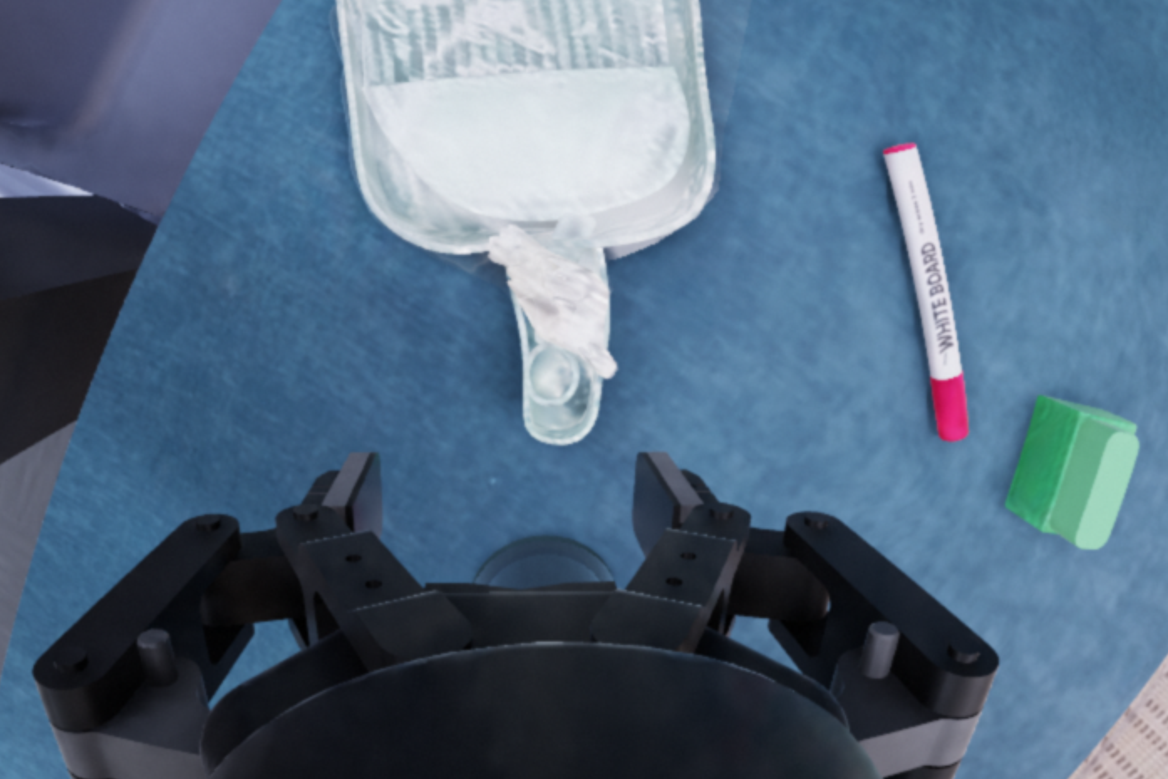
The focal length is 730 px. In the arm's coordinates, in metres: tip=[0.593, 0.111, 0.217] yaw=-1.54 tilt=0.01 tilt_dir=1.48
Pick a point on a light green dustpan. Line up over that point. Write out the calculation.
Light green dustpan: pixel (558, 156)
Going straight down, the gripper lands at: (503, 369)
Error right in the image ≈ 0.020 m
Error up in the image ≈ 0.089 m
Image right, in the arm's axes = (cos(yaw), sin(yaw)) = (cos(-1.54), sin(-1.54)) = (0.031, -1.000)
Image up, in the arm's axes = (-sin(yaw), cos(yaw)) = (1.000, 0.031)
Move = error right · image right + error up · image up = 0.020 · (0.031, -1.000) + 0.089 · (1.000, 0.031) = (0.090, -0.017) m
New position = tip + move = (0.593, 0.111) + (0.090, -0.017) = (0.683, 0.094) m
Distance to move = √(0.090² + (-0.017)²) = 0.092 m
Lined up already (within 0.02 m)? 0.092 ≥ 0.02, so no
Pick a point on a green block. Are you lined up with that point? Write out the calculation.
Green block: pixel (1063, 441)
Going straight down, the gripper lands at: (503, 369)
Error right in the image ≈ 0.282 m
Error up in the image ≈ -0.026 m
Image right, in the arm's axes = (cos(yaw), sin(yaw)) = (cos(-1.54), sin(-1.54)) = (0.031, -1.000)
Image up, in the arm's axes = (-sin(yaw), cos(yaw)) = (1.000, 0.031)
Move = error right · image right + error up · image up = 0.282 · (0.031, -1.000) + (-0.026) · (1.000, 0.031) = (-0.017, -0.283) m
New position = tip + move = (0.593, 0.111) + (-0.017, -0.283) = (0.576, -0.172) m
Distance to move = √((-0.017)² + (-0.283)²) = 0.284 m
Lined up (within 0.02 m)? 0.284 ≥ 0.02, so no
